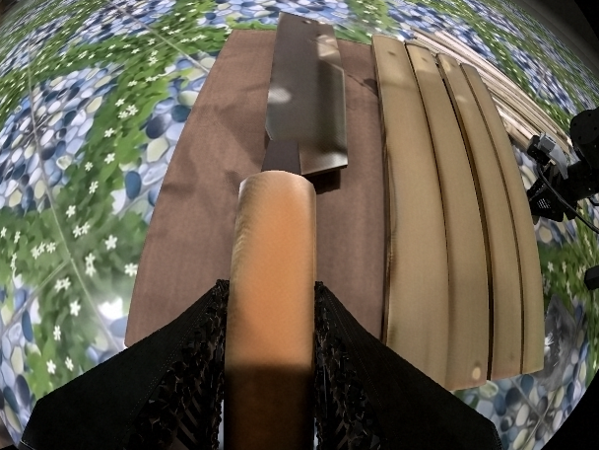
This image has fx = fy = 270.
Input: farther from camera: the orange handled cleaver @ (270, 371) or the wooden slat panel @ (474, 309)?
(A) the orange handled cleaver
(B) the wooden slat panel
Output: B
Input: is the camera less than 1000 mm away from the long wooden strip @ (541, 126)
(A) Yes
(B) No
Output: A
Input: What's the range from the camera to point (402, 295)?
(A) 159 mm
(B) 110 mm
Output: B
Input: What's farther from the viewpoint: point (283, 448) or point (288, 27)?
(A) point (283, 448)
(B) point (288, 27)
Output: B
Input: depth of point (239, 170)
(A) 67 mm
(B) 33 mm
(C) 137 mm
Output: C
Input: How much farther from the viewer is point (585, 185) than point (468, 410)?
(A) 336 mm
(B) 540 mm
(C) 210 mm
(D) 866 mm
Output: C
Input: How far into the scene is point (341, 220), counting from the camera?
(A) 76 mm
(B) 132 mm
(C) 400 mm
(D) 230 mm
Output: B
